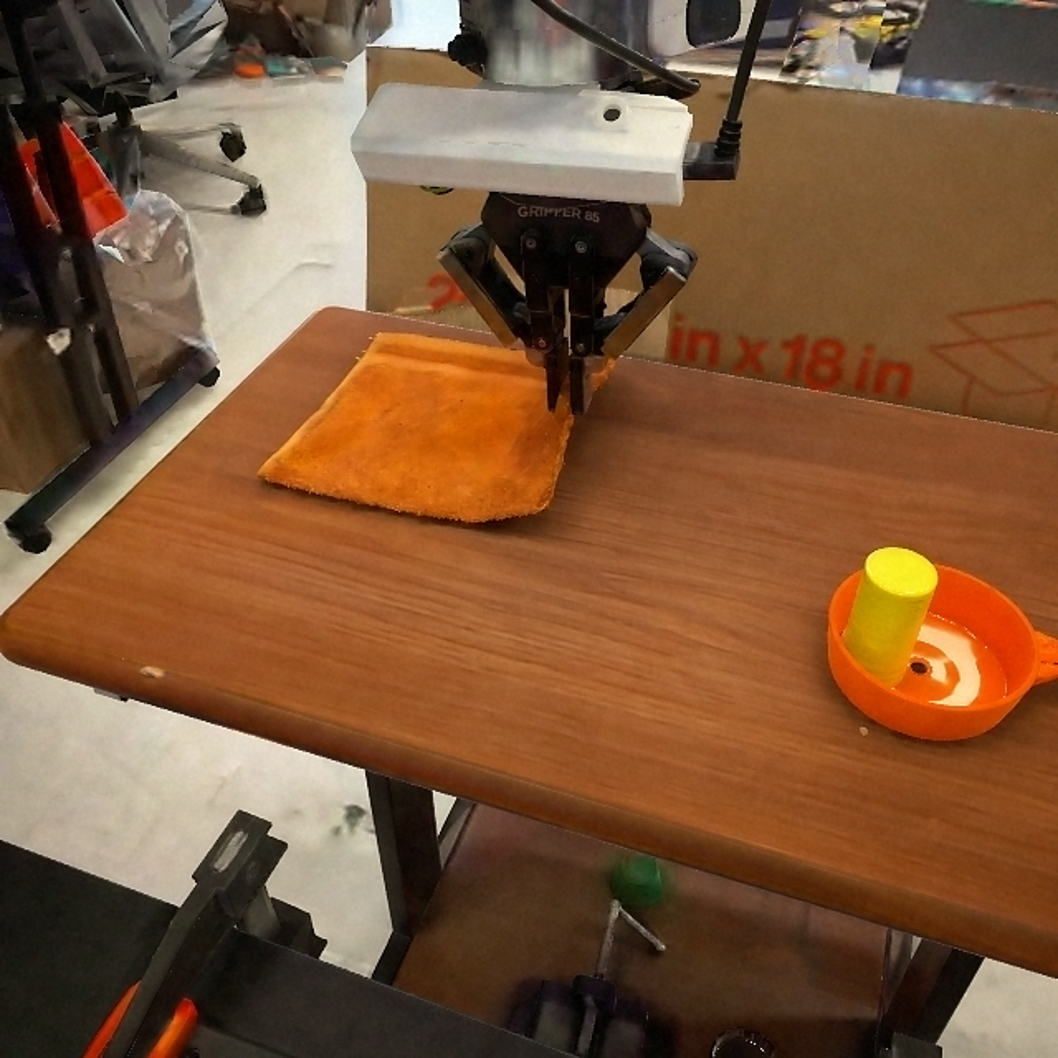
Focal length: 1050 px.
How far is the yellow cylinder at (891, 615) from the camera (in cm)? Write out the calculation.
True size: about 2.9 cm
Edges: (853, 601), (921, 626)
Size in the image = sqrt((921 - 853)^2 + (626 - 601)^2) = 72 px
Depth = focal length * true size / size in the image = 1050 * 2.9 / 72 = 42.3 cm
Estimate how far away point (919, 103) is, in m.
0.60
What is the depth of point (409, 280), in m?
0.75
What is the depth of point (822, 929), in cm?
112.4
